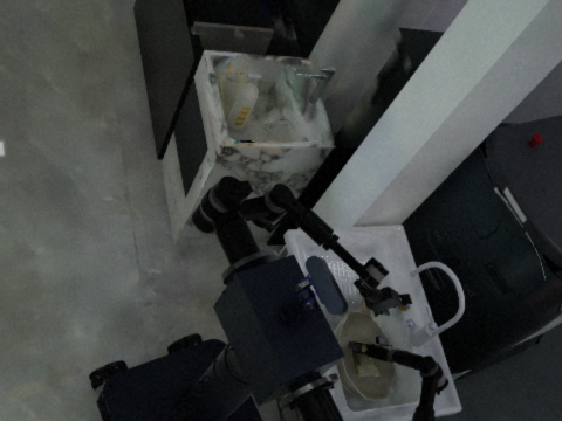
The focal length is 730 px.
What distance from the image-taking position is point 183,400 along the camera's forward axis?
2607mm

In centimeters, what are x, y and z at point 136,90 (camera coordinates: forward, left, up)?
(358.0, 69.6, 57.9)

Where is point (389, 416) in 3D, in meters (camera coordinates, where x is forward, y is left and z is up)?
(2.318, -0.344, -0.657)

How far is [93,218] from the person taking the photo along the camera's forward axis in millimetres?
3167

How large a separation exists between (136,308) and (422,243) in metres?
1.188

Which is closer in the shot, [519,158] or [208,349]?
[519,158]

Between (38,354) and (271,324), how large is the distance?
4.377 feet

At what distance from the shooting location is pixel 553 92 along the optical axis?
352.0cm

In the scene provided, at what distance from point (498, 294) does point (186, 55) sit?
1.514m

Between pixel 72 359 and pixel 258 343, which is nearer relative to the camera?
pixel 258 343

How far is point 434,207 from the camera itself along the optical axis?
269.8cm

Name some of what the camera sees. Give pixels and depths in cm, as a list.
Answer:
- white tap (422,337): 244.3 cm
- bottle (234,115): 274.5 cm

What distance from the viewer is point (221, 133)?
102.98 inches

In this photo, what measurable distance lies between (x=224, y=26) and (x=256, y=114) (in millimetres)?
377

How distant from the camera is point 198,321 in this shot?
3094mm

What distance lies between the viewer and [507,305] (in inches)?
98.34

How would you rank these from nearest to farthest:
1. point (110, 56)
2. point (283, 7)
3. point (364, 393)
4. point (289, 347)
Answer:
1. point (289, 347)
2. point (364, 393)
3. point (283, 7)
4. point (110, 56)

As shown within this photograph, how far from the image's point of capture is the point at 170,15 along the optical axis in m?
3.168
